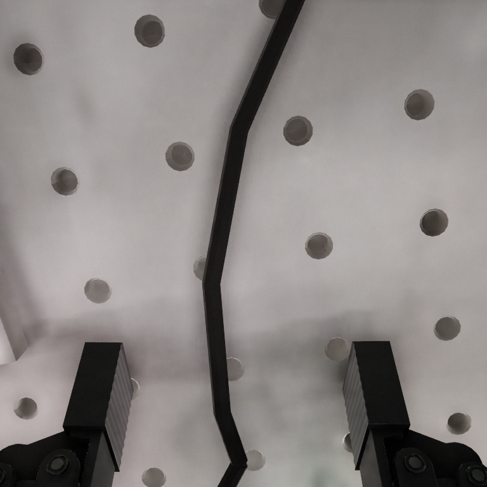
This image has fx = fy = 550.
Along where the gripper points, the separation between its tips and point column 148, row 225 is 0.021 m.
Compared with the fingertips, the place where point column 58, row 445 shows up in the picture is lower.
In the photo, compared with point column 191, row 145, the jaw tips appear lower.
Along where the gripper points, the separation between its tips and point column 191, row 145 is 0.028 m.
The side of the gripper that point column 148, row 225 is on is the left.
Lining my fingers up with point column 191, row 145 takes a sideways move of 0.009 m to the left.
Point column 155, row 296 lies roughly 0.025 m from the fingertips.
